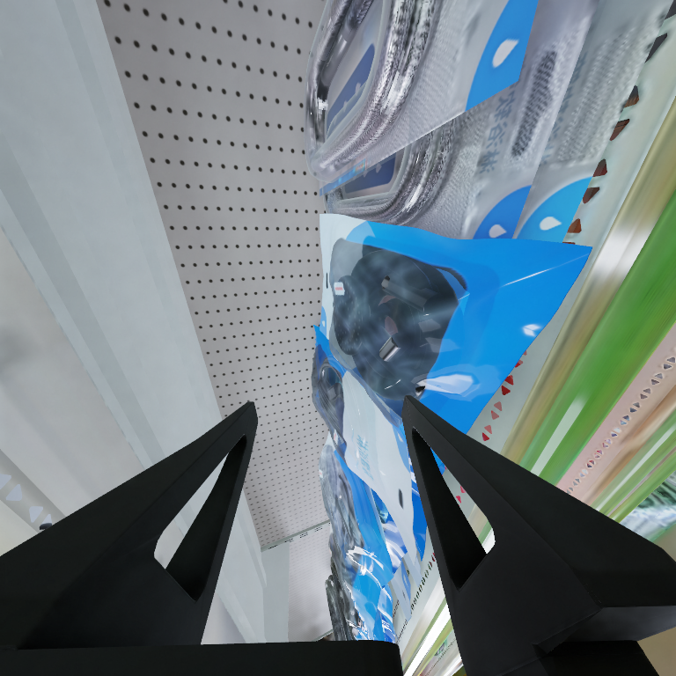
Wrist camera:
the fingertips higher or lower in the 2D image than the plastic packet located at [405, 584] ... Higher.
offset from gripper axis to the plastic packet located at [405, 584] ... Right: 0.110 m, then down: 0.422 m.
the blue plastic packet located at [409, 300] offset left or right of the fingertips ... Right: 0.045 m.
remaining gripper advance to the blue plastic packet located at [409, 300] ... 0.038 m.
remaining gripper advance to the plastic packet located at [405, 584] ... 0.041 m.
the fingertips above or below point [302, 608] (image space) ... Above.
